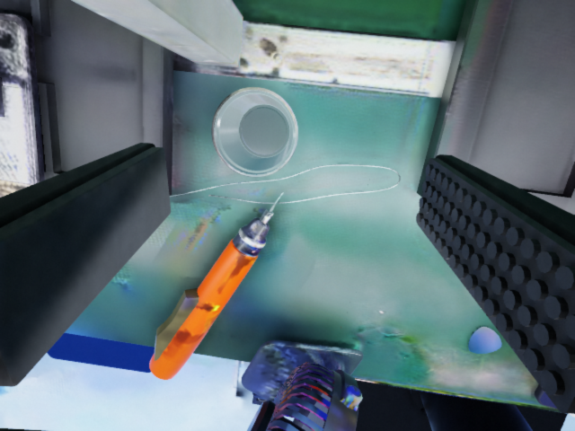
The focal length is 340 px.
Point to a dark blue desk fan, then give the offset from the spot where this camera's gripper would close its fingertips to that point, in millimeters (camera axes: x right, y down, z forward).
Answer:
(309,374), offset (15, 141, 163)

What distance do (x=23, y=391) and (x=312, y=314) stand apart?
161.9cm

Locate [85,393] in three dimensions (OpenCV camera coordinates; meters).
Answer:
(-0.796, 0.704, 1.357)

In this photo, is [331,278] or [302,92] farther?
[331,278]

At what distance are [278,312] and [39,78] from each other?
308 mm

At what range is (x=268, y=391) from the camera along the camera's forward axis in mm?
368

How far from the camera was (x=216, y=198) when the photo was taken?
329 mm

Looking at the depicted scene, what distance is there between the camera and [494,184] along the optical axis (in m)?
0.071

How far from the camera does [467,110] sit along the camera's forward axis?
0.869ft

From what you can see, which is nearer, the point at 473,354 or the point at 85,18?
the point at 85,18

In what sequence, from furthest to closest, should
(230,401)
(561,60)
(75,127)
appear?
(230,401) > (75,127) > (561,60)

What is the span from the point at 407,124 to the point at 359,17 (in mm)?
95

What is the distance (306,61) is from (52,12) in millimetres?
214

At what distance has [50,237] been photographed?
0.053 metres

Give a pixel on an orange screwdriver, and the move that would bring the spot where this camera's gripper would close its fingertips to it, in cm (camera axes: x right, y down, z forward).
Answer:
(180, 347), offset (-10.8, 14.4, 22.7)

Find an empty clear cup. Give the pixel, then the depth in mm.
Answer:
(246, 126), 305 mm

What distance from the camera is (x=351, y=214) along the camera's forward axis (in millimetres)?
320

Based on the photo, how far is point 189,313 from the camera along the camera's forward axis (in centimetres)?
33.0

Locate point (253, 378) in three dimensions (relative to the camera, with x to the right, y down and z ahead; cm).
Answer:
(-3.6, 17.3, 36.5)

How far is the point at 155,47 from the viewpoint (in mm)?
275
